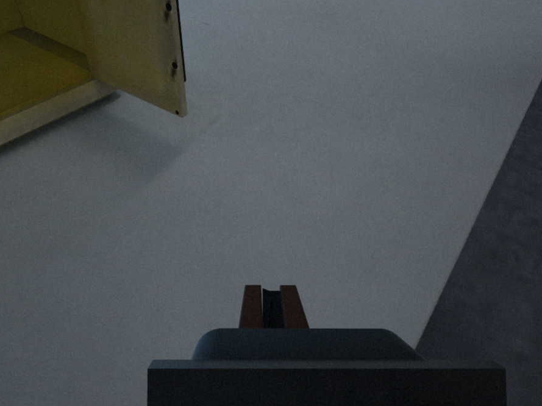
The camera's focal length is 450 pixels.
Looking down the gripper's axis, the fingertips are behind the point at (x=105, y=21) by 32.2 centimeters.
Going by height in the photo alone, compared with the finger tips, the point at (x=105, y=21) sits higher.
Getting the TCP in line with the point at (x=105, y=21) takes 13.2 centimeters to the left and 7.4 centimeters up.
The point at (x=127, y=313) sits 18.6 centimeters from the gripper's fingertips.
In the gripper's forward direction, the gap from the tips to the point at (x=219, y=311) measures 13.7 centimeters.
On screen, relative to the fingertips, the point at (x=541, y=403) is lower.
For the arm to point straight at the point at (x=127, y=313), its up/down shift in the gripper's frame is 9.7 centimeters down.
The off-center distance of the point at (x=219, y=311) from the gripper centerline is 2.4 centimeters to the left.
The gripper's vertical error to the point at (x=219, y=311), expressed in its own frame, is 9.7 centimeters down.
